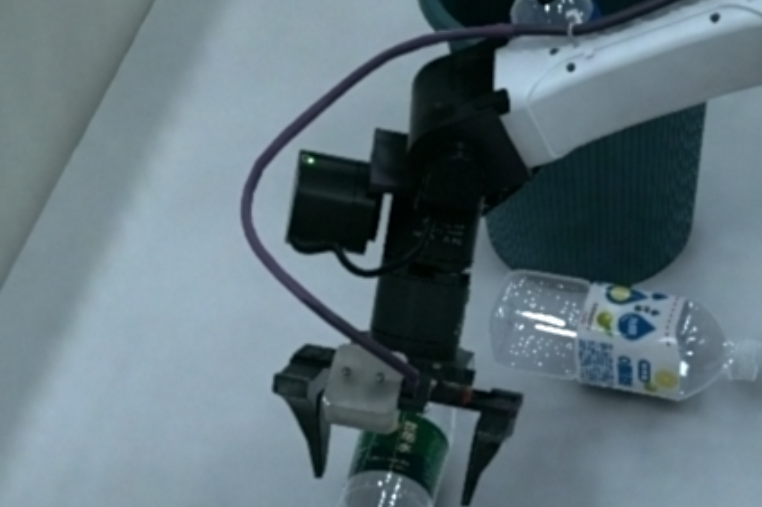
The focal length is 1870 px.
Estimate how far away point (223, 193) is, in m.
1.555
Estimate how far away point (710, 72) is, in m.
1.042
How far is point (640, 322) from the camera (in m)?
1.345
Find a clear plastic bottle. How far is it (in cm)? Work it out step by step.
Pixel: (660, 337)
Edge pixels: (490, 313), (738, 359)
Apparent size = √((738 − 490)² + (359 − 313)²) = 252 px
Real size ≈ 18.2 cm
Distance from the camera = focal length × real size ÷ apparent size = 1870 × 18.2 ÷ 252 = 135.1 cm
